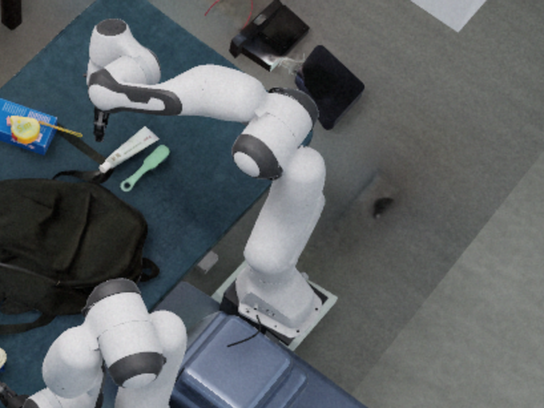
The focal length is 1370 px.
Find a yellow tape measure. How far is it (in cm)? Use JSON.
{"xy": [24, 134], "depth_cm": 348.4}
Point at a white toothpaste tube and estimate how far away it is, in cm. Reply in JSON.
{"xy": [129, 148], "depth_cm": 357.4}
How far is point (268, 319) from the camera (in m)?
3.405
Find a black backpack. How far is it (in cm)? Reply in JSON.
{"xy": [73, 227], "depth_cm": 343.4}
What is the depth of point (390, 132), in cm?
458.3
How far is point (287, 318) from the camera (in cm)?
335.8
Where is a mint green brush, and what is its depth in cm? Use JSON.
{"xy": [149, 164], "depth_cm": 355.9}
